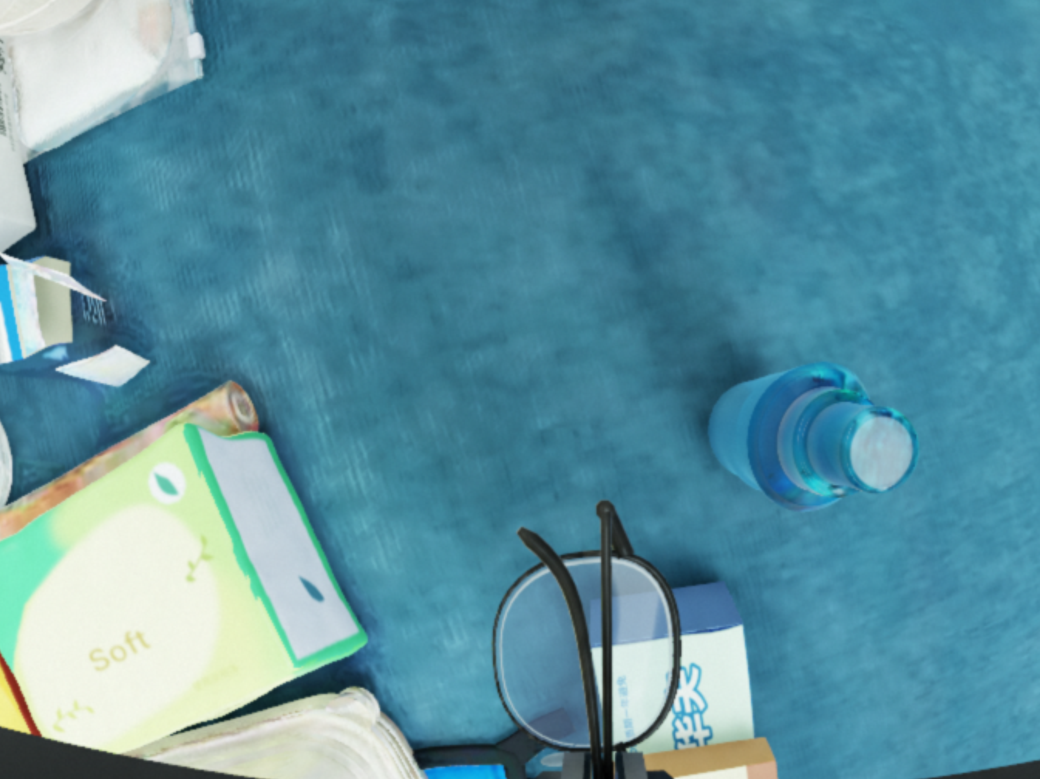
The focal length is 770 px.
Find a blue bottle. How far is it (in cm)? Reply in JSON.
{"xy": [839, 435], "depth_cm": 15.5}
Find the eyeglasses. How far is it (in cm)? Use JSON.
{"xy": [597, 640], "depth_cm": 17.9}
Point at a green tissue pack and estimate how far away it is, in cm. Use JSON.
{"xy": [178, 637], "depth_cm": 24.0}
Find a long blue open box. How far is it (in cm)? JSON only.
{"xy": [28, 297], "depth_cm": 26.6}
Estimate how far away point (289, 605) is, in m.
0.25
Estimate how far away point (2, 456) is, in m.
0.30
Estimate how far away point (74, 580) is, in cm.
23.9
